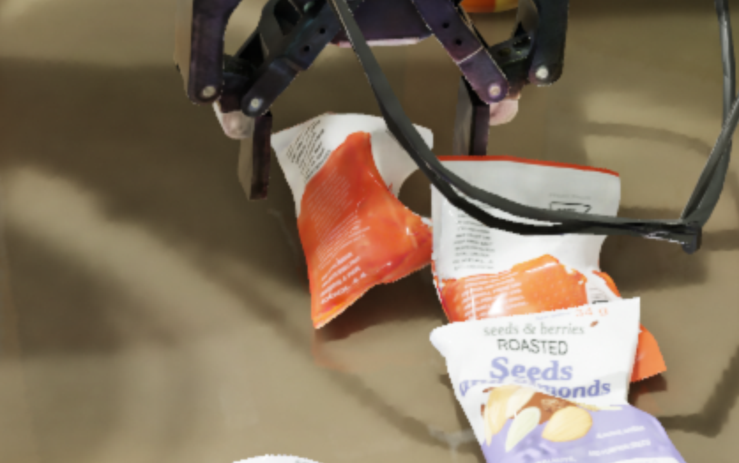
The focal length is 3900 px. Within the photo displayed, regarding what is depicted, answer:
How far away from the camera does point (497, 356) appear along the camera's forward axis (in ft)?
4.63

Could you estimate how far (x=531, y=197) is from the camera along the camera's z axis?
1.46 meters

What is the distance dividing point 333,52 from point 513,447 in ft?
0.91

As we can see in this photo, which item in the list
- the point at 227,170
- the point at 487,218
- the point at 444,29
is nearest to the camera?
the point at 487,218

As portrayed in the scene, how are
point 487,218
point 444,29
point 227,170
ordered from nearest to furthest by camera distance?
point 487,218
point 444,29
point 227,170

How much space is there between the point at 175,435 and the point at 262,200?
141 millimetres

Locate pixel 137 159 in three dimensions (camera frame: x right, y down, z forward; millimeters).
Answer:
(-92, -28, 1541)

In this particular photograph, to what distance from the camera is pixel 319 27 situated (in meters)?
1.42

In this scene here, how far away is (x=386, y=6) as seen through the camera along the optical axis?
142.4 cm

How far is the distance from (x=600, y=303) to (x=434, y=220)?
71 mm

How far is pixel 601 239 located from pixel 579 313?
1.87 inches

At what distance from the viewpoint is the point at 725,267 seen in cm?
149.1

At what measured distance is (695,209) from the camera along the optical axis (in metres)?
1.35

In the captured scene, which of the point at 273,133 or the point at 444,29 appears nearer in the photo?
the point at 444,29

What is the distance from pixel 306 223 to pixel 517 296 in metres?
0.10

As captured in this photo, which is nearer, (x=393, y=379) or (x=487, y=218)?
(x=487, y=218)

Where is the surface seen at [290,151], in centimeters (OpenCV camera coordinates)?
(-3.0, -3.1, 151.0)

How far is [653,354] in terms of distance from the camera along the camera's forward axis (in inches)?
56.39

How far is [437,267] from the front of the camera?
57.19 inches

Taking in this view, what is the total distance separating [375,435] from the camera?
4.639 ft

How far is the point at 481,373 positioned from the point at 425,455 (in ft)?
0.12

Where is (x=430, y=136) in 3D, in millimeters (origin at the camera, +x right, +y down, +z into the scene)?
(24, -37, 1514)

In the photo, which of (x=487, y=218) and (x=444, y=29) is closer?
(x=487, y=218)
